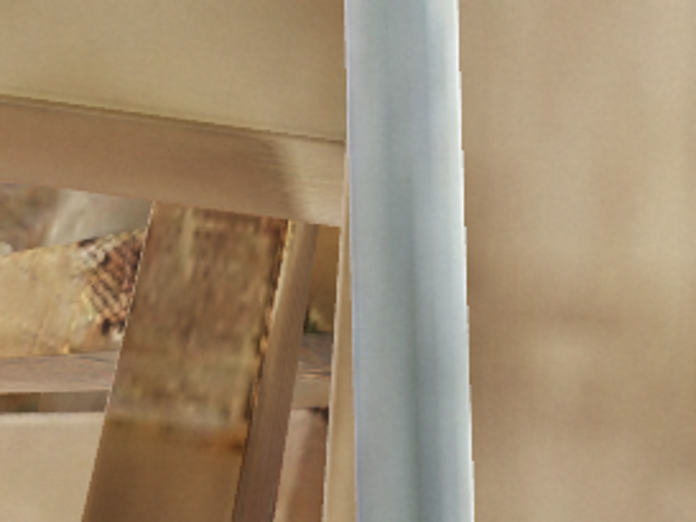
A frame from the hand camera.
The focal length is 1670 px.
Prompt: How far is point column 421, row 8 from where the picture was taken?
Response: 101 mm.

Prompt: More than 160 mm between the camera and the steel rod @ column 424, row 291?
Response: No.

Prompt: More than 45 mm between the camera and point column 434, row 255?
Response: Yes.

